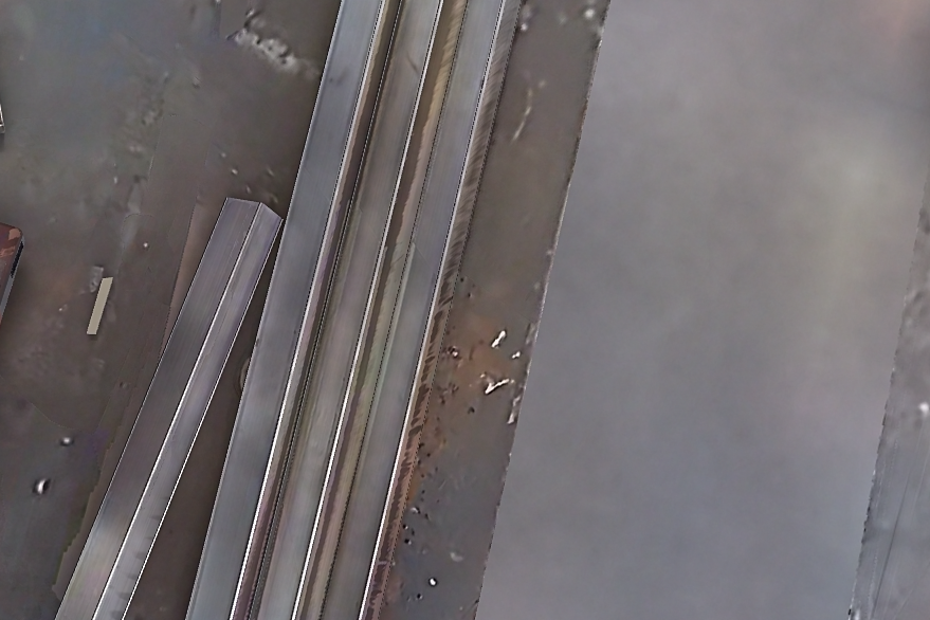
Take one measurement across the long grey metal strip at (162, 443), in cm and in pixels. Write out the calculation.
True size ≈ 5.5 cm
Edge pixels: (130, 430), (189, 455)
Size in pixels = √((189 − 130)² + (455 − 430)²) = 64 px
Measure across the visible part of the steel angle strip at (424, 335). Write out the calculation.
True size ≈ 4.9 cm
Edge pixels: (390, 328), (443, 340)
Size in pixels = √((443 − 390)² + (340 − 328)²) = 54 px
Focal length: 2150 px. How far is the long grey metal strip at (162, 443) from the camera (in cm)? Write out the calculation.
Distance = focal length × true size ÷ size in pixels = 2150 × 5.5 ÷ 64 = 184.8 cm
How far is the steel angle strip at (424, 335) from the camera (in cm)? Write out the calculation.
Distance = focal length × true size ÷ size in pixels = 2150 × 4.9 ÷ 54 = 195.1 cm
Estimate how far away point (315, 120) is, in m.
1.936
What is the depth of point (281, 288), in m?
1.895
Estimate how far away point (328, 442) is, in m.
1.854
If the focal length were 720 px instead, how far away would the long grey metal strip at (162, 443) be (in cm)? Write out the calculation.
Distance = focal length × true size ÷ size in pixels = 720 × 5.5 ÷ 64 = 61.9 cm
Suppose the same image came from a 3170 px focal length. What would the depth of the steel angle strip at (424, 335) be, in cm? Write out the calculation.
Distance = focal length × true size ÷ size in pixels = 3170 × 4.9 ÷ 54 = 287.6 cm
